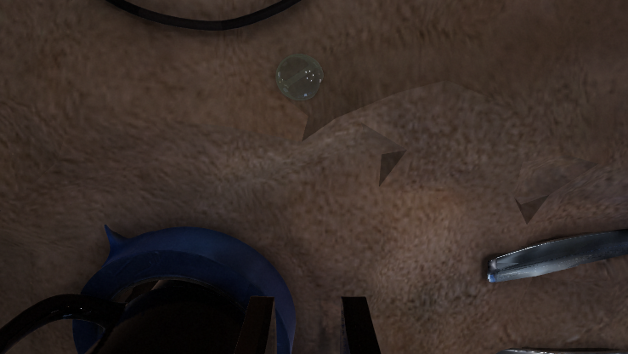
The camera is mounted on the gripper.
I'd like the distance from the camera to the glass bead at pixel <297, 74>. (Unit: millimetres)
147
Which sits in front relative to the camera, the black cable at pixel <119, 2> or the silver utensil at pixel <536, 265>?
black cable
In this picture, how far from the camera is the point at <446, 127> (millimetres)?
145
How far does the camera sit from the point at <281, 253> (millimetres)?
187
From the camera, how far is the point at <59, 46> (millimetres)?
150
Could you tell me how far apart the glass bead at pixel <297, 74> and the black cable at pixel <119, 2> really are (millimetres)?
71
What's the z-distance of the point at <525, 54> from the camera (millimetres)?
143
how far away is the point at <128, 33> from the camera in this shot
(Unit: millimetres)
141
